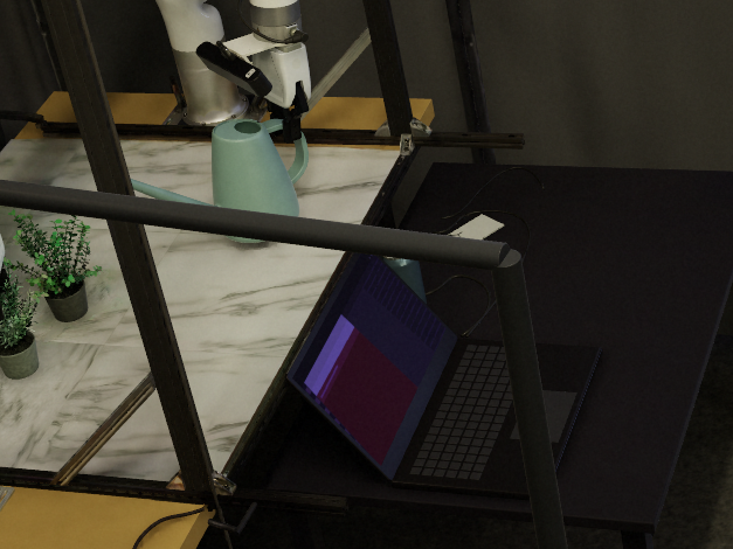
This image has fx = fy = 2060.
is the camera less than 6.9 metres away from the green leafy plant at pixel x=61, y=299
A: Yes B: No
=> A: Yes
Depth estimate for the pale teal watering can at pixel x=234, y=171, please.
A: 1.54 metres B: 6.93 metres C: 3.26 metres
=> C: 3.26 metres
Of the point at x=597, y=250 and the point at x=282, y=393, which lies nearer to the camera?
A: the point at x=282, y=393 B: the point at x=597, y=250
=> A: the point at x=282, y=393
Length of the straight line joining the point at x=282, y=393 and the green spiky potted plant at pixel x=8, y=331?
A: 0.43 metres B: 0.30 metres
=> A: 0.43 metres
camera to the green spiky potted plant at pixel x=8, y=331 distance pls
A: 0.81 metres B: 1.59 metres C: 3.11 metres D: 6.09 metres
=> C: 3.11 metres
